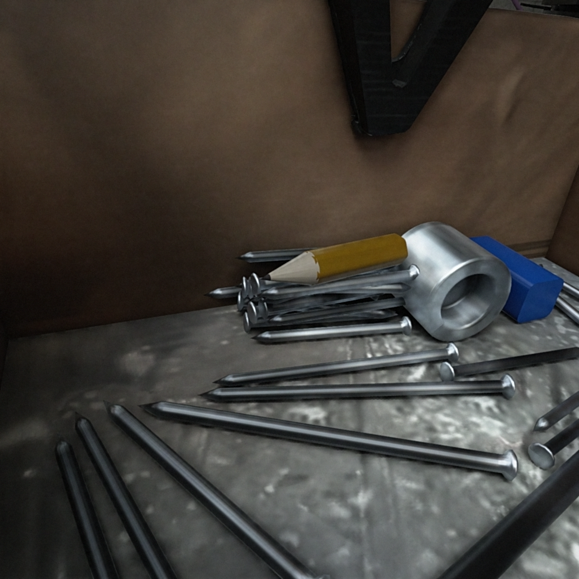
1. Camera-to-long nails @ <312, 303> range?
10 cm
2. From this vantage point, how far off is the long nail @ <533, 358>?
10 cm
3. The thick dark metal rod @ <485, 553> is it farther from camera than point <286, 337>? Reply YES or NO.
NO
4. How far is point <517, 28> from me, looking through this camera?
11 cm
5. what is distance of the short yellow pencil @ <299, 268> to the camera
9 cm
